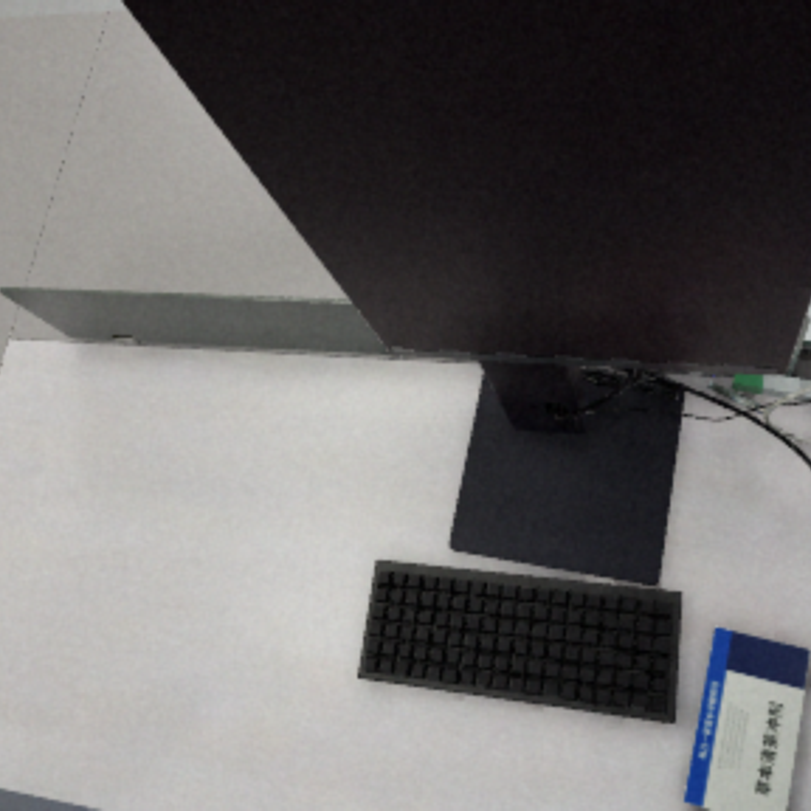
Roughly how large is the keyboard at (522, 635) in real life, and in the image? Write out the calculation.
Actual size ≈ 35.6 cm
Edge pixels: (366, 613), (678, 658)
Size in the image = √((678 - 366)² + (658 - 613)²) = 315 px
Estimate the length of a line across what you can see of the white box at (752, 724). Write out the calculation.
Actual size ≈ 9.8 cm
Edge pixels: (699, 715), (797, 732)
Size in the image = √((797 - 699)² + (732 - 715)²) = 99 px
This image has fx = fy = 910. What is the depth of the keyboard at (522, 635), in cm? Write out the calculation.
Depth = focal length × actual size / size in the image = 910 × 35.6 / 315 = 102.8 cm
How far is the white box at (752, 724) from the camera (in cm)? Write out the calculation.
Depth = focal length × actual size / size in the image = 910 × 9.8 / 99 = 90.1 cm
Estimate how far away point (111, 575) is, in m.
1.192
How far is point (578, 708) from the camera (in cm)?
98.7
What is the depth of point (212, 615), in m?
1.141
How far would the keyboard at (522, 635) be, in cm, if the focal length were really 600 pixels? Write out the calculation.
Depth = focal length × actual size / size in the image = 600 × 35.6 / 315 = 67.8 cm
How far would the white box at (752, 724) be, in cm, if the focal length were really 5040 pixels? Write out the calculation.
Depth = focal length × actual size / size in the image = 5040 × 9.8 / 99 = 498.9 cm
